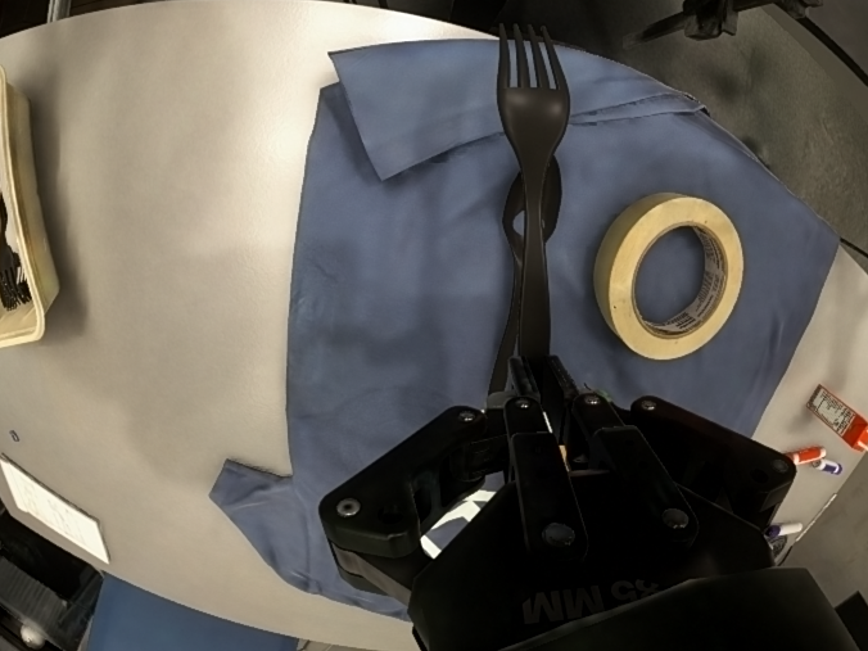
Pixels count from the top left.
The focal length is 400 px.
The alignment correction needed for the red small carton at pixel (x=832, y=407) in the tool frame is 39.2 cm to the right and 9.9 cm down.
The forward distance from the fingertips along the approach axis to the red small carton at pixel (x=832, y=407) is 9.8 cm.
